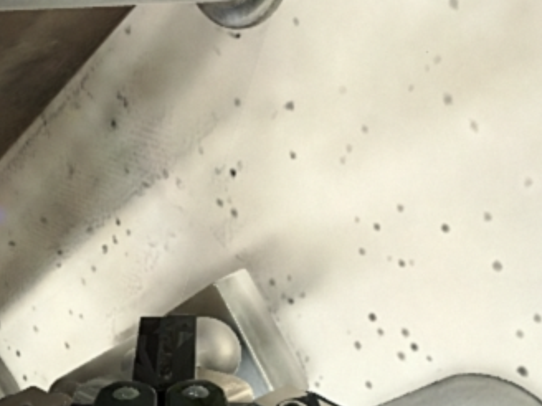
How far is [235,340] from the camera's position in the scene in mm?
282

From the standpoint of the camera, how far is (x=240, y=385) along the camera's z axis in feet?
0.579

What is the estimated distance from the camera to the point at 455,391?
0.275 metres

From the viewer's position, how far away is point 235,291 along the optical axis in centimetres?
31.1

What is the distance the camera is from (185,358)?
0.180 metres

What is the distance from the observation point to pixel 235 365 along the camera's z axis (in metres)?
0.280
